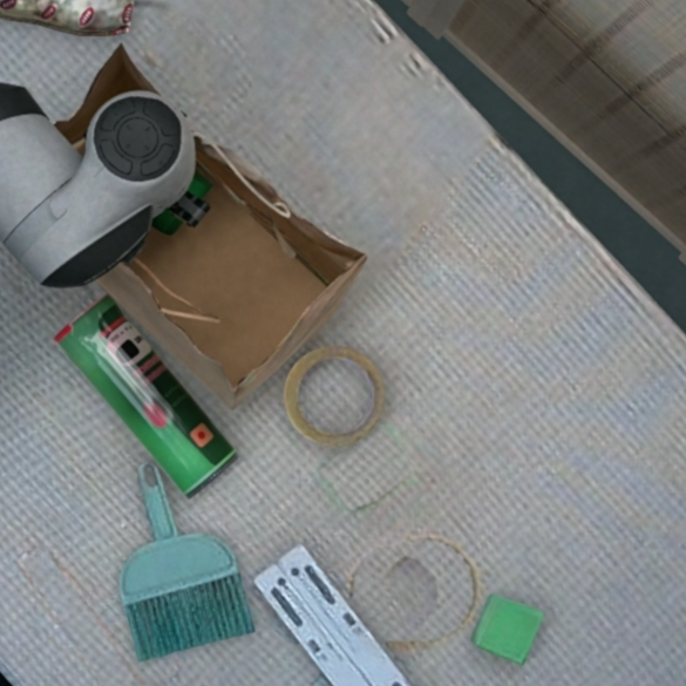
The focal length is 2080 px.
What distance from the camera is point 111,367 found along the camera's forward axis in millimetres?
2050

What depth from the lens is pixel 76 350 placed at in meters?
2.055

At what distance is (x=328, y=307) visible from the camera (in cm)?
193.1

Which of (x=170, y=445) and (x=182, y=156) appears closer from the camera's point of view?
(x=182, y=156)

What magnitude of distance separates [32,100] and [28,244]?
4.75 inches

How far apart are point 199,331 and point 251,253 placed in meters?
0.095

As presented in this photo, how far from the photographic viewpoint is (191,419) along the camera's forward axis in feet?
6.760

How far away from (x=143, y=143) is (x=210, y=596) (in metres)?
0.634

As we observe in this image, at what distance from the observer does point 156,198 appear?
1.687m

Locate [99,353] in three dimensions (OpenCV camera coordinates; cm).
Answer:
(-24.0, 1.0, 204.9)

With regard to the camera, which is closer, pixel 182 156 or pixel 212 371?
pixel 182 156

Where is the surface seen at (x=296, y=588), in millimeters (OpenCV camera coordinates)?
(-48, 248, 2110)

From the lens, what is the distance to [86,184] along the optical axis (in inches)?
64.51

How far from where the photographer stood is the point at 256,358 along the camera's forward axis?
83.66 inches

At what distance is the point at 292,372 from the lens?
2.085 meters

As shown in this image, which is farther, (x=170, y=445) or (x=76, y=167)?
(x=170, y=445)

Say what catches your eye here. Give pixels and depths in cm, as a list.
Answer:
- green can [110,367]: 205.0 cm
- green cube block [497,618]: 208.8 cm
- folded laptop stand [345,617]: 211.5 cm
- crumpled packet [61,0]: 208.2 cm
- yellow tape roll [365,371]: 208.9 cm
- small teal brush [175,570]: 210.8 cm

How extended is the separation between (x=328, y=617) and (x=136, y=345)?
339 mm
